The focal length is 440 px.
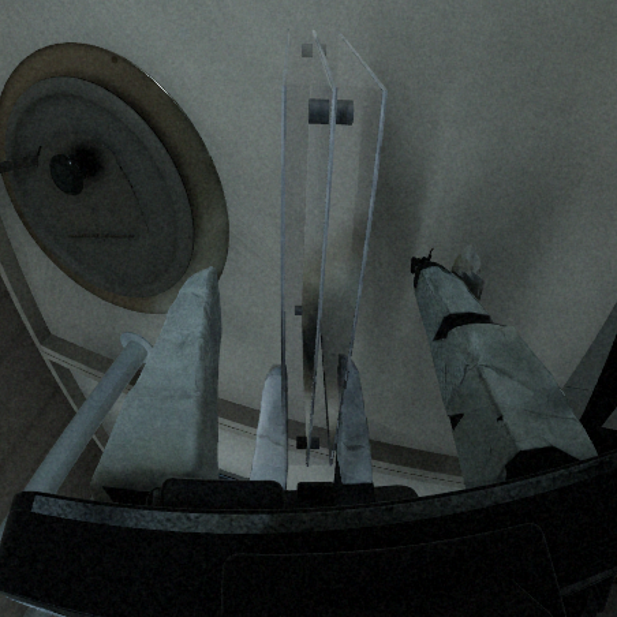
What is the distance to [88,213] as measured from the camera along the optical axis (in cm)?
39.1

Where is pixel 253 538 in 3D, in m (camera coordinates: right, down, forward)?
(-0.007, 0.029, 0.050)

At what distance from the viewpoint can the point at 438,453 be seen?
510 mm

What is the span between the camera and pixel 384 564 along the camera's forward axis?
0.04 m

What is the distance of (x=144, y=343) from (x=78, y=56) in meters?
0.35

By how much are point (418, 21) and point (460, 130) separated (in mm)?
75

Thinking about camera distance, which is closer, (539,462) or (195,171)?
(539,462)

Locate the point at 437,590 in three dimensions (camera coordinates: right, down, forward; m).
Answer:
(0.013, 0.030, 0.037)

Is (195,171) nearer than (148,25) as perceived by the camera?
No

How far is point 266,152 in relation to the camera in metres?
0.30

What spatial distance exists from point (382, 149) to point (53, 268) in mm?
435

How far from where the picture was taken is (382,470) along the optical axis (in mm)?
518

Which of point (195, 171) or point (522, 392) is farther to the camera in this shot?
point (195, 171)

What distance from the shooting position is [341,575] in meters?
0.04

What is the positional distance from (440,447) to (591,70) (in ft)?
1.43

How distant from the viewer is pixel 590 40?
7.20 inches

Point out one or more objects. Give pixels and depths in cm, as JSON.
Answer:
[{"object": "sign", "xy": [326, 180], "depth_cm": 9.6}]

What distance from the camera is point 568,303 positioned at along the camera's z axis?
31.3 cm
